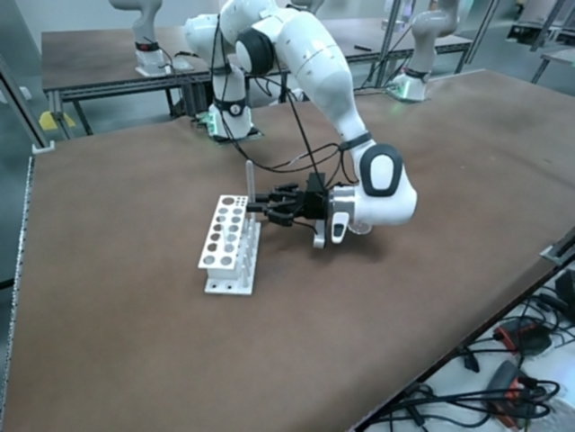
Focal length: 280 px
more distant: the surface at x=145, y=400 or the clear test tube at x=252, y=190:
The clear test tube at x=252, y=190
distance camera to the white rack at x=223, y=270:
62.1 cm
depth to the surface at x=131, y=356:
52.0 cm
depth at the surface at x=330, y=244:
74.8 cm
